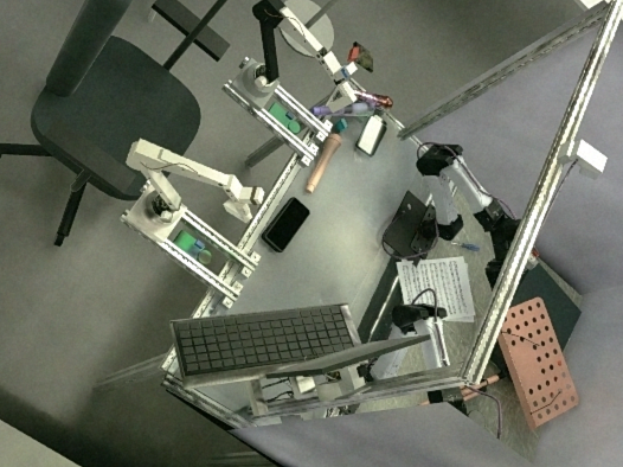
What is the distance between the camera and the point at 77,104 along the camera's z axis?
242.1 centimetres

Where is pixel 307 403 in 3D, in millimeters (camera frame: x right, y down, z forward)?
(-10, 408, 1857)

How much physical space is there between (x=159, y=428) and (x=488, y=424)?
115.5cm

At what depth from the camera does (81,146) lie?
7.095 ft

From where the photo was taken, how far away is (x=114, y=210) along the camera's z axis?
2901 millimetres

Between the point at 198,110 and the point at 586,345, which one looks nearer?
the point at 198,110

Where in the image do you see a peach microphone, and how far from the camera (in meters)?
(335,140), 2.507 meters

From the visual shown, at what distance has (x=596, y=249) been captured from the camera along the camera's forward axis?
278.8cm

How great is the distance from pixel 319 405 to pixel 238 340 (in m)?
0.248

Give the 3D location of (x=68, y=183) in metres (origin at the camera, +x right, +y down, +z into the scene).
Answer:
(-0.883, -0.183, 2.838)

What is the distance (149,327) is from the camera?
9.356ft

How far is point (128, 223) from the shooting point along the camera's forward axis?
82.51 inches

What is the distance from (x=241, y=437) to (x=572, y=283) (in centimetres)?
152.8

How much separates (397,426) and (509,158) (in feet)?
4.331

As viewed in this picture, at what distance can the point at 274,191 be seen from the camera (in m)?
2.395

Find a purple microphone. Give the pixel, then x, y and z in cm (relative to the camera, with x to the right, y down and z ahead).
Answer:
(363,112), at (17.3, -40.6, 258.4)

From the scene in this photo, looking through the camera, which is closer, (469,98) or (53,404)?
(469,98)

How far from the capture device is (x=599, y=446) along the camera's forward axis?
2470 mm

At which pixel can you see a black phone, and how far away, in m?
[290,218], 2.369 m

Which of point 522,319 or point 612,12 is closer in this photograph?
point 612,12
